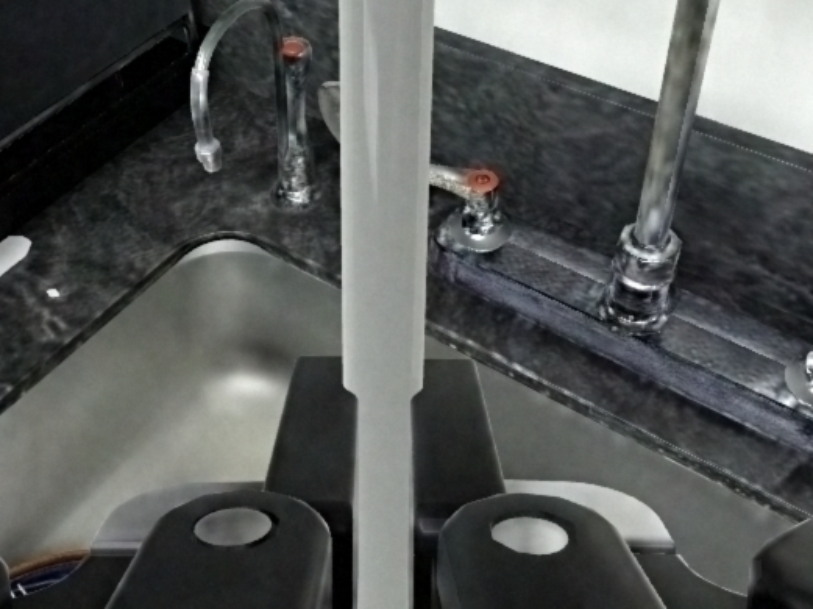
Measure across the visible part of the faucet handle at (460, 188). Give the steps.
Actual size ≈ 3.9 cm
Edges: (432, 185), (497, 193)
Size in the image = √((497 - 432)² + (193 - 185)²) = 65 px
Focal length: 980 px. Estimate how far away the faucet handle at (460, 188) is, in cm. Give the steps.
Depth = focal length · actual size / size in the image = 980 · 3.9 / 65 = 58.8 cm
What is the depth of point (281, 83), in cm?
59.0
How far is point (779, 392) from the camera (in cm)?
49.4
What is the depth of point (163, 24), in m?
0.672
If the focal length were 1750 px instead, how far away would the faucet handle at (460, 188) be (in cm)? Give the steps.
Depth = focal length · actual size / size in the image = 1750 · 3.9 / 65 = 105.0 cm
